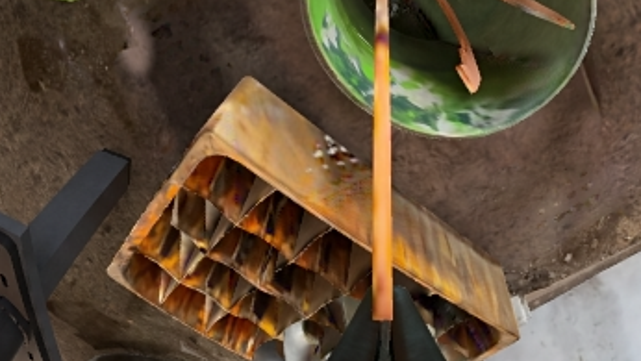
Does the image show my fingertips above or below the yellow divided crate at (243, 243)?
below

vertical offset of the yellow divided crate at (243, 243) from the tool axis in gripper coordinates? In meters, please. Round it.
down: 0.20m

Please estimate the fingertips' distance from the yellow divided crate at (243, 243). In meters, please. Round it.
0.37m

